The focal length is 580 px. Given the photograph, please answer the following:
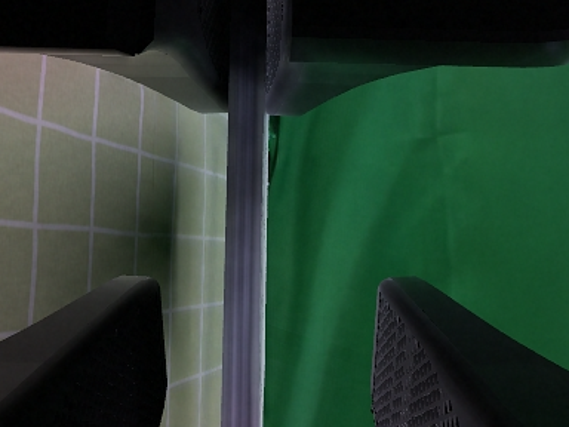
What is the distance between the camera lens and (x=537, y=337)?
0.446 meters

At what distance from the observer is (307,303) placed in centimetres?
50.7

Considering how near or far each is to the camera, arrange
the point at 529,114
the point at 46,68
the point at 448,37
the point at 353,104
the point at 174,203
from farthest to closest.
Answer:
the point at 353,104 > the point at 529,114 > the point at 174,203 > the point at 46,68 > the point at 448,37

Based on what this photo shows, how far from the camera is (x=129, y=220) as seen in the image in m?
0.333

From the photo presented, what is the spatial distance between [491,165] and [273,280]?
0.678 feet

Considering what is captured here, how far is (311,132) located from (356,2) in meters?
0.492

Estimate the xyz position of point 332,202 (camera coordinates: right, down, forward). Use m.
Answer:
(0.042, -0.010, 0.509)

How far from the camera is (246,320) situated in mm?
77

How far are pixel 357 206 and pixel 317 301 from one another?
0.089 meters

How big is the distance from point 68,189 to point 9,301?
0.062 m

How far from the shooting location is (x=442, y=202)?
478mm

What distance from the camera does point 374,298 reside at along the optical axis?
492mm

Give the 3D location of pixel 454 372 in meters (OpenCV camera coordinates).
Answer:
(0.016, 0.015, 0.056)

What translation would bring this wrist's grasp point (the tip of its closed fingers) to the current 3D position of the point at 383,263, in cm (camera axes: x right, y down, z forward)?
(8.6, 2.2, 39.7)

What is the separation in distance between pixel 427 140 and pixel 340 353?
0.639ft

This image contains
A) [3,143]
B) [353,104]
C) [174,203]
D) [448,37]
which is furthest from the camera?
[353,104]

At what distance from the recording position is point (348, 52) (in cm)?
3.7

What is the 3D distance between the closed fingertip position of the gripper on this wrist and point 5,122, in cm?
20.3

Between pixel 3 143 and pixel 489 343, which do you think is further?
pixel 3 143

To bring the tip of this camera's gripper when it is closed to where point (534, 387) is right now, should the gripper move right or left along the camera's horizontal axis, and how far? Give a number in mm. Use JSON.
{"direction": "right", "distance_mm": 25}

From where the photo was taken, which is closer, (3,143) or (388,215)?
(3,143)

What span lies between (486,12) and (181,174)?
361 mm

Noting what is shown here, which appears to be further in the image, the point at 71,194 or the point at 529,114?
the point at 529,114

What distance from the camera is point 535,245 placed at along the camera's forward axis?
45.1cm

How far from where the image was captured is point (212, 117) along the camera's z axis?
0.430 meters

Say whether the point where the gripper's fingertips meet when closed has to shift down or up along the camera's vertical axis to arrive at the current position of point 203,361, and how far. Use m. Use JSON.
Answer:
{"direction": "down", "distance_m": 0.083}

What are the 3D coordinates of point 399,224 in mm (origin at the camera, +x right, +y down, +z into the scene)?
(96, 9, 490)
